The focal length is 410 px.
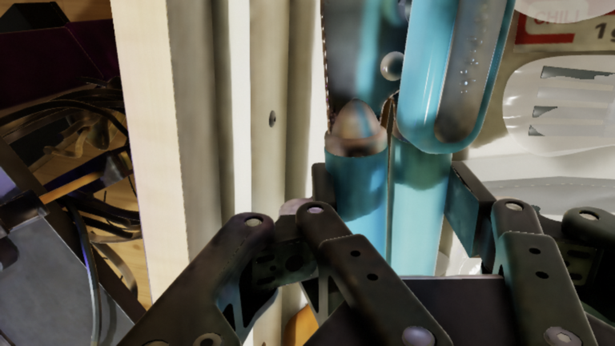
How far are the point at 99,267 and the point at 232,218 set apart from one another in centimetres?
21.7

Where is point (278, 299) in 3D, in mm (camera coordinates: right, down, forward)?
(-18, 78, 255)

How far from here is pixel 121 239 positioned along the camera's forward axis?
0.348 m

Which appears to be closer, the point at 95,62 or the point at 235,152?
the point at 235,152

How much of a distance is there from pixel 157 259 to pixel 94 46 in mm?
417

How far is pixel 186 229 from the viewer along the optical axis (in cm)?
15.2

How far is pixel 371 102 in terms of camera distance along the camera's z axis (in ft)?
0.486

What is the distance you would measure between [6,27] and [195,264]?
3.271 feet

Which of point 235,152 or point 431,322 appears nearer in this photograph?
point 431,322

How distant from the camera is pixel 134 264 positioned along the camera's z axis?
1.297 metres

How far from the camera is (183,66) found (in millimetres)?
135

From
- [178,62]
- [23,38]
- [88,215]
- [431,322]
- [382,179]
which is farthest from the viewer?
[88,215]

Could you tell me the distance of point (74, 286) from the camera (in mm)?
290

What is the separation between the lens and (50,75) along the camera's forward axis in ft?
1.360

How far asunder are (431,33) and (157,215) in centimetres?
11.2

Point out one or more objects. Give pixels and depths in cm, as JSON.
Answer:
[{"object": "black cord", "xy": [76, 214], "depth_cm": 28.5}, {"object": "white plastic utensil", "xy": [535, 97], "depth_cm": 18.0}, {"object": "spice packet", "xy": [598, 30], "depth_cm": 16.6}]

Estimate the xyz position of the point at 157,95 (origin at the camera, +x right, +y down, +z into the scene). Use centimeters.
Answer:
(-4.8, -2.5, 13.3)

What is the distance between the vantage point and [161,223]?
15.4cm
